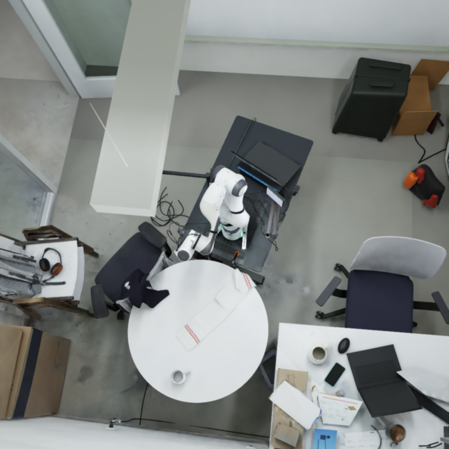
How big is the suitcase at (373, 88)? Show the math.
Physical size ≈ 66.5 cm
Edge pixels: (364, 136), (380, 60)
Size in the image = √((380 − 364)² + (136 − 60)²) = 78 px
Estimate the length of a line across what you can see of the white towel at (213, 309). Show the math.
Physical size ≈ 61.4 cm
Edge pixels: (181, 342), (248, 275)
Size in the image = √((248 − 181)² + (342 − 275)²) = 95 px
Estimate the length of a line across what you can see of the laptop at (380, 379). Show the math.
Physical size ≈ 41.5 cm
Edge pixels: (367, 349), (396, 413)
Size in the image = √((396 − 367)² + (413 − 349)²) = 70 px
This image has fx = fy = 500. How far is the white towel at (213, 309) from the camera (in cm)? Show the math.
Distance from the camera = focal length × physical size ÷ size in the image = 500 × 61.4 ÷ 95 = 323.2 cm
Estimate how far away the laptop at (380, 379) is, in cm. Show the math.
Distance from the camera = focal length × physical size ÷ size in the image = 500 × 41.5 ÷ 70 = 296.4 cm
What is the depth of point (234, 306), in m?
3.28
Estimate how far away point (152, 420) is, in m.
3.79
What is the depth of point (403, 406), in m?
2.88
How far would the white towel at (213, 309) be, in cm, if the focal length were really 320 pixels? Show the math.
Distance from the camera = focal length × physical size ÷ size in the image = 320 × 61.4 ÷ 95 = 206.8 cm
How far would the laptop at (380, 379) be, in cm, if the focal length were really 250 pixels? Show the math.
Distance from the camera = focal length × physical size ÷ size in the image = 250 × 41.5 ÷ 70 = 148.2 cm
